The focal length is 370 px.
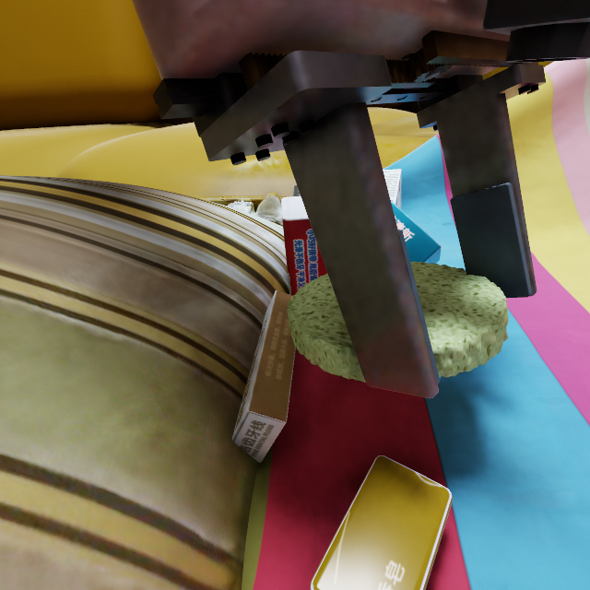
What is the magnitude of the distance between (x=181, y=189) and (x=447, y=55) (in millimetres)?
357

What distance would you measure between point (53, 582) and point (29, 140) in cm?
68.5

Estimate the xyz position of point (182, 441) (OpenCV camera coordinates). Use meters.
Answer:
(-0.038, 0.049, 0.123)

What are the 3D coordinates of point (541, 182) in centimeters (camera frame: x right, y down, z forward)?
(20.4, -9.4, 30.3)

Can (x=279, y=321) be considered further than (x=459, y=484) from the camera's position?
Yes

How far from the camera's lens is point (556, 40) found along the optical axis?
0.076 meters

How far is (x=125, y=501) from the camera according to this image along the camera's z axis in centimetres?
10.3

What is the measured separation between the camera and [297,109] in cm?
7.1

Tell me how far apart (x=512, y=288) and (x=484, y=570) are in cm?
9.5

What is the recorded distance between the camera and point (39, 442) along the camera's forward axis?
0.335ft

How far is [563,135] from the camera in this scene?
30.1cm

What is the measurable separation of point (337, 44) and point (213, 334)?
0.118m

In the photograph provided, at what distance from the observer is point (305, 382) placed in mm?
183

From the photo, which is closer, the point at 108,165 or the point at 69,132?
the point at 108,165

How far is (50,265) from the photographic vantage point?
0.497 ft

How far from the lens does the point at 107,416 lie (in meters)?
0.115

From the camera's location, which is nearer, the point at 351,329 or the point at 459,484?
the point at 351,329
